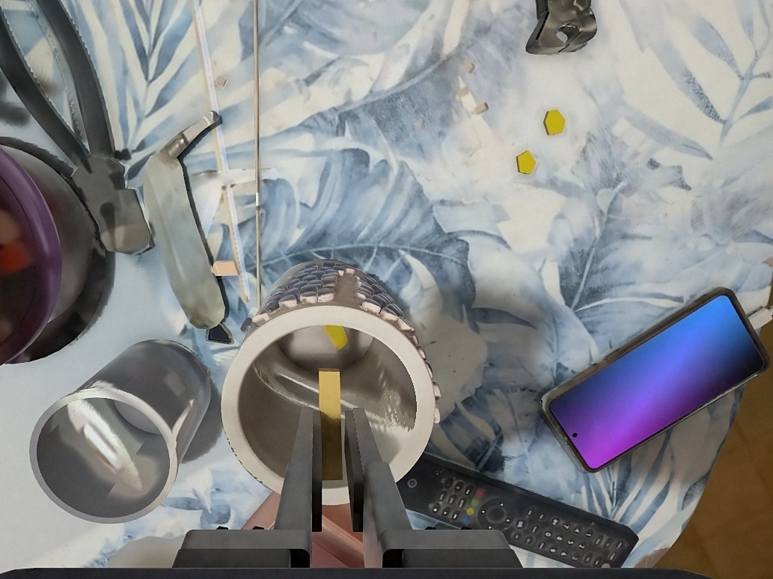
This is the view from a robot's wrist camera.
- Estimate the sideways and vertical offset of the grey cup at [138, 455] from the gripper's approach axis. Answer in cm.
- left by 13.2 centimetres, then down by 9.0 centimetres
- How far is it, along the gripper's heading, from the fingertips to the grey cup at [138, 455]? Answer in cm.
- 13.9 centimetres
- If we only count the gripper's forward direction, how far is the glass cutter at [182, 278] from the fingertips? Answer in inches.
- 5.8 inches
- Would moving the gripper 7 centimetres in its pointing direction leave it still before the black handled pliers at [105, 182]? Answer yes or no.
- yes
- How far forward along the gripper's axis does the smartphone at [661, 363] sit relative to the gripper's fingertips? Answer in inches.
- 6.6 inches
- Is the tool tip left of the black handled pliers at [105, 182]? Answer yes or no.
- no
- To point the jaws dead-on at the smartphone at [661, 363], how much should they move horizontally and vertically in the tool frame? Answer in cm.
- right by 24.6 centimetres, then down by 3.2 centimetres
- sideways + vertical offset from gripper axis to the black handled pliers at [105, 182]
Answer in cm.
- left by 14.6 centimetres, then up by 9.6 centimetres
